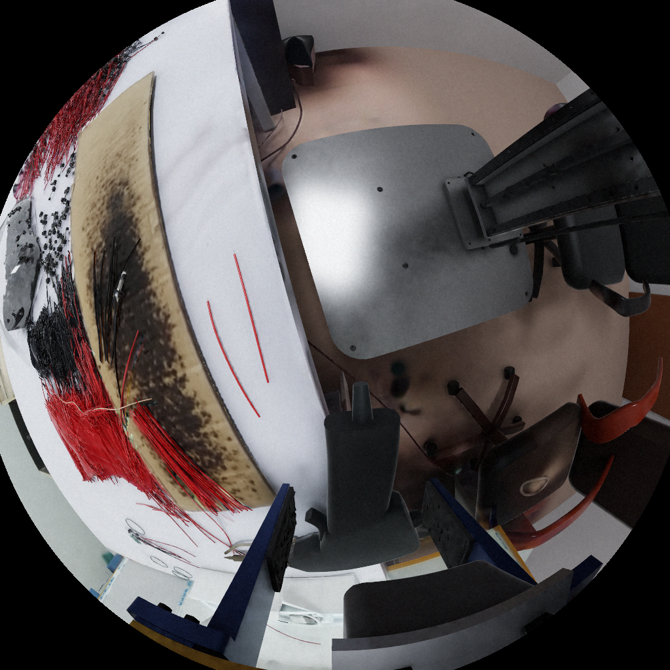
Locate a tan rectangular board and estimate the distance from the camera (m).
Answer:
(114, 169), 0.103 m

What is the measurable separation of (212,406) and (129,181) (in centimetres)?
17.1

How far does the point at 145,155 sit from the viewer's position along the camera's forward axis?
0.334 feet

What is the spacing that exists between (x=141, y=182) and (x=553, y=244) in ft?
4.08

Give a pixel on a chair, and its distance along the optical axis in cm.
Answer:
(589, 434), 39.4 cm

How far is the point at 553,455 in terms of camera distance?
1.569 ft

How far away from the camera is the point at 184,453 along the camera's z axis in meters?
0.14

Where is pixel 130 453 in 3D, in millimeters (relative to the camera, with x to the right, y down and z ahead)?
(-178, 103, 143)

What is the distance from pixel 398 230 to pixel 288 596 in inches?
24.17

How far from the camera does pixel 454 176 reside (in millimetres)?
446

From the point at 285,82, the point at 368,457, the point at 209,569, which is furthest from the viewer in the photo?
the point at 285,82

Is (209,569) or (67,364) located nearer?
(67,364)

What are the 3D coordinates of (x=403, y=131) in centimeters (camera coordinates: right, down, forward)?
(16.3, -48.4, 42.7)

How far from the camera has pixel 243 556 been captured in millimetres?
156

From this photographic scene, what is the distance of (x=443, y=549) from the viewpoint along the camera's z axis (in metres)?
0.07

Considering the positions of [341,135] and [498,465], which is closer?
[341,135]

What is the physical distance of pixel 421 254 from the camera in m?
0.48

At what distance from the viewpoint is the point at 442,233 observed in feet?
1.55

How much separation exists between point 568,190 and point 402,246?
1.149ft

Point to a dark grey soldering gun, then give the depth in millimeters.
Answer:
(366,440), 118 millimeters
